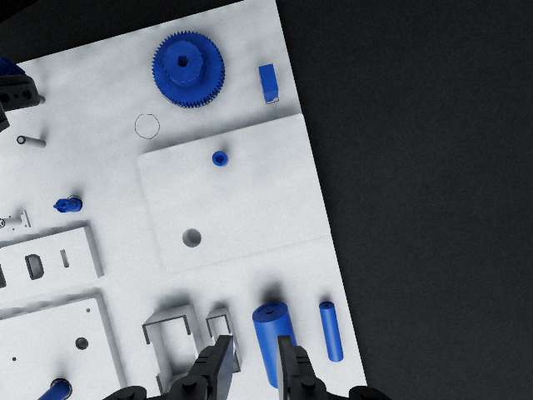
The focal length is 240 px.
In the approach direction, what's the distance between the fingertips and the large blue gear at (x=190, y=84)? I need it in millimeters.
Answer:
64 mm along the approach axis.
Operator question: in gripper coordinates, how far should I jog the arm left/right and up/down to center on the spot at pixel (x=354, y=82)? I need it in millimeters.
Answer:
The alignment correction needed for the spot at pixel (x=354, y=82) in the gripper's own frame is 87 mm to the right and 199 mm up.
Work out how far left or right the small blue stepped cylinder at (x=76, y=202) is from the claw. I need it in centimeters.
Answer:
About 16.9 cm to the left.
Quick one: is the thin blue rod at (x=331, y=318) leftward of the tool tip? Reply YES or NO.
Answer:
NO
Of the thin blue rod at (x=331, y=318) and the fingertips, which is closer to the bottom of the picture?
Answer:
The fingertips are closer to the bottom edge than the thin blue rod at (x=331, y=318).
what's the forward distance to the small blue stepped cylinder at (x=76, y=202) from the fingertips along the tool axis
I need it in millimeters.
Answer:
Around 92 mm to go.
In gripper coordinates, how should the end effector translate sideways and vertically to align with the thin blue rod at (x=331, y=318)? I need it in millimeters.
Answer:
It's 64 mm to the right and 14 mm down in the gripper's frame.
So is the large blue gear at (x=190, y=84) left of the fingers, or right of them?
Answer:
From what I can see, left.
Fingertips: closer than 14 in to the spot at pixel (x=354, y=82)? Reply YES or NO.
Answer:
YES
